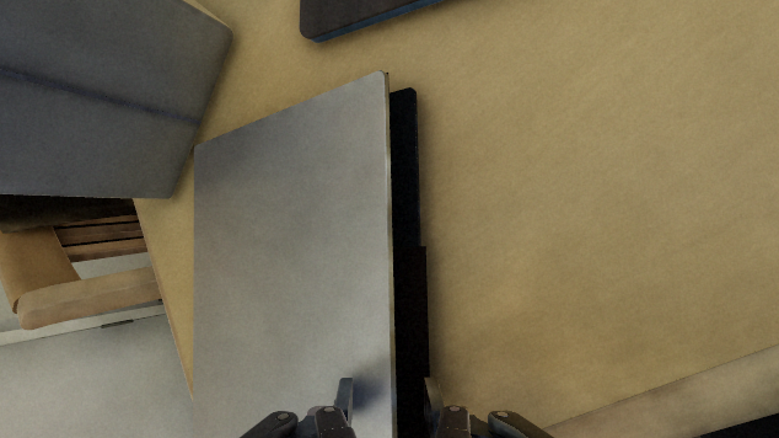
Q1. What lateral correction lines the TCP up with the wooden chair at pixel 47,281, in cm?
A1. 37.2 cm to the left.

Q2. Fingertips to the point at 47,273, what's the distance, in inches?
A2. 17.2 in.

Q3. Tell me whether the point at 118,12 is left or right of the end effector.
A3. Left.

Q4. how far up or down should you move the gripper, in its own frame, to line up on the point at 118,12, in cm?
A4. 25.3 cm up.

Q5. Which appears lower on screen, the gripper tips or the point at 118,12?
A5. The gripper tips.

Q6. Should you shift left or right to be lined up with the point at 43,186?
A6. Left.

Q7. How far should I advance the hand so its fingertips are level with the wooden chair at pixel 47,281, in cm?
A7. 19.5 cm.

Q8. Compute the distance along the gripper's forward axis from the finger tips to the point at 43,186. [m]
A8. 0.089 m.

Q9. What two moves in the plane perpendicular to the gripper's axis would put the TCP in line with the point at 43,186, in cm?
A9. 28.2 cm to the left, then 13.0 cm up.

